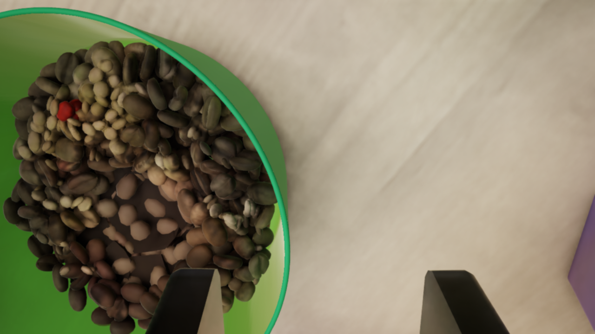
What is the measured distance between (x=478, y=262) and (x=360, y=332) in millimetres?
52

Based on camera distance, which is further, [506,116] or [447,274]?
[506,116]

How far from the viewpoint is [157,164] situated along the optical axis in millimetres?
171

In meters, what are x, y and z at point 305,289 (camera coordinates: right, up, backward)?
(0.003, -0.046, -0.194)

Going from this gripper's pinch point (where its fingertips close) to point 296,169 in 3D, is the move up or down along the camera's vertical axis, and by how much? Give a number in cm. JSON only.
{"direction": "up", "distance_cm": 2.3}

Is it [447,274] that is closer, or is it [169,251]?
[447,274]

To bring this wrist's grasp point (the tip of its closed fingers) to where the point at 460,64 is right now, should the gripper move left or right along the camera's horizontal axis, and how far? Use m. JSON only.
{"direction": "right", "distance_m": 0.045}

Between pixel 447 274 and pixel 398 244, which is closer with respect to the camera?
pixel 447 274

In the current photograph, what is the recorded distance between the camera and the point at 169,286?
2.85 inches

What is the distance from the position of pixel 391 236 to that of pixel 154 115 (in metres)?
0.089

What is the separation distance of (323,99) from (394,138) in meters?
0.026

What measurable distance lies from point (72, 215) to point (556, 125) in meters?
0.160

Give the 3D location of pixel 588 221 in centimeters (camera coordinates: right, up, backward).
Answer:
(9.0, -1.7, -16.2)

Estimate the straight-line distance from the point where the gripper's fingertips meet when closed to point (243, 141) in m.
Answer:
0.087

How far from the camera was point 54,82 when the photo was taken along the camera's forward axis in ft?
0.545

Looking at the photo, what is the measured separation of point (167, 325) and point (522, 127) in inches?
5.16

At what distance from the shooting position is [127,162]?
0.172 meters

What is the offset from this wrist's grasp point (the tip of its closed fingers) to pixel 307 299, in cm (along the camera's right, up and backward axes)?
(0.0, -2.6, -11.2)

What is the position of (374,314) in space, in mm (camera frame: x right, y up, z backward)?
(28, -54, -191)

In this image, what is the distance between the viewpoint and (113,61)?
0.159 metres

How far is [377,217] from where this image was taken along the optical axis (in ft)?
0.585

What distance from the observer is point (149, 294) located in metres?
0.177

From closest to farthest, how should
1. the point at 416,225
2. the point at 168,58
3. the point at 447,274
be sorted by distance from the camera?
1. the point at 447,274
2. the point at 168,58
3. the point at 416,225

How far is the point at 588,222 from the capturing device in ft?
0.530

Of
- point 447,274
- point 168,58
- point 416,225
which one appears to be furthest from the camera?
point 416,225

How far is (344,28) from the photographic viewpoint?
0.160 meters

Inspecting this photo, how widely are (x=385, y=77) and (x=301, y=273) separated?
7.8cm
